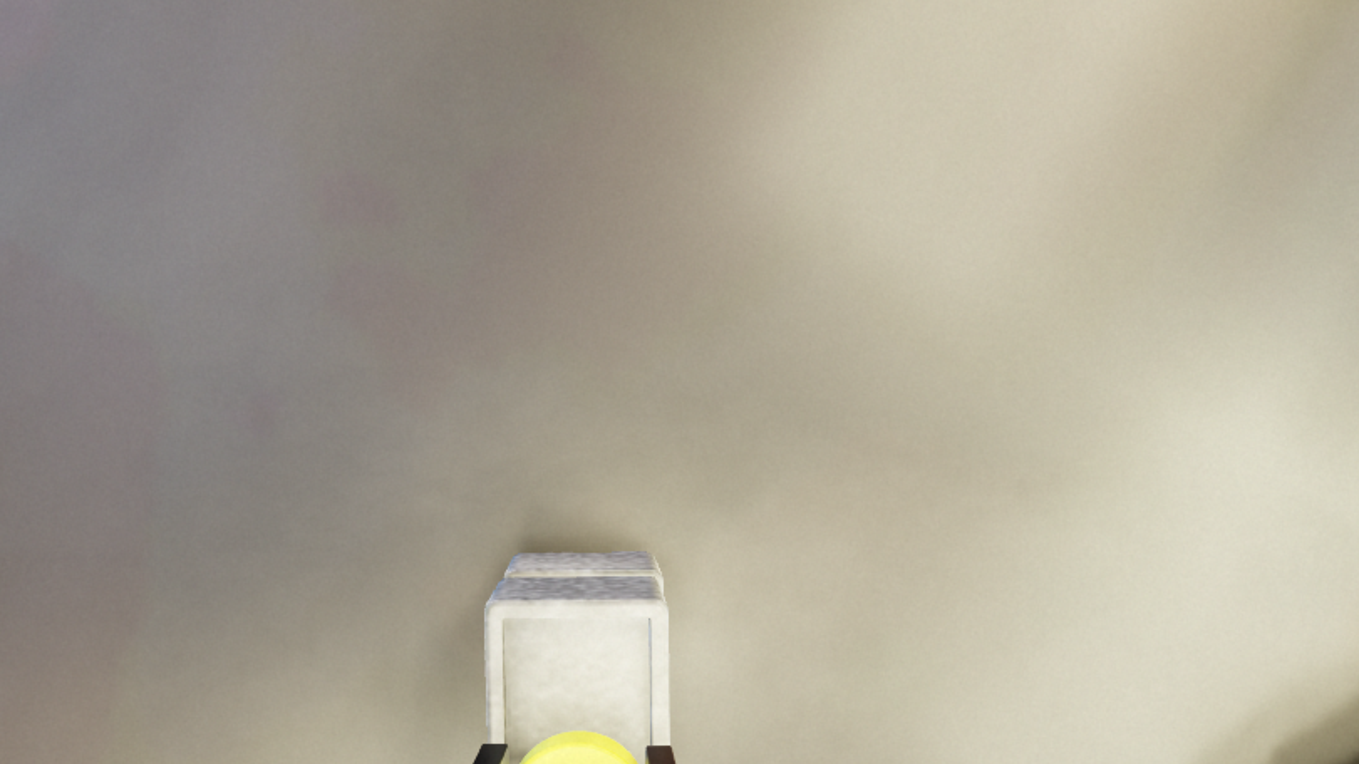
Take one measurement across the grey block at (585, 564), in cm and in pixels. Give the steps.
Actual size ≈ 5.1 cm
Endpoints: (512, 558), (660, 572)
Size in pixels = √((660 − 512)² + (572 − 558)²) = 149 px
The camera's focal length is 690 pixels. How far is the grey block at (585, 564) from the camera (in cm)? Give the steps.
Depth = focal length × actual size / size in pixels = 690 × 5.1 / 149 = 23.6 cm
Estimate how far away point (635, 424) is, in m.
0.24
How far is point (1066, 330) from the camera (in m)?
0.24
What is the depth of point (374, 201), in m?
0.23
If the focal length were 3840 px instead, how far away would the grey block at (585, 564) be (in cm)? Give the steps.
Depth = focal length × actual size / size in pixels = 3840 × 5.1 / 149 = 131.4 cm
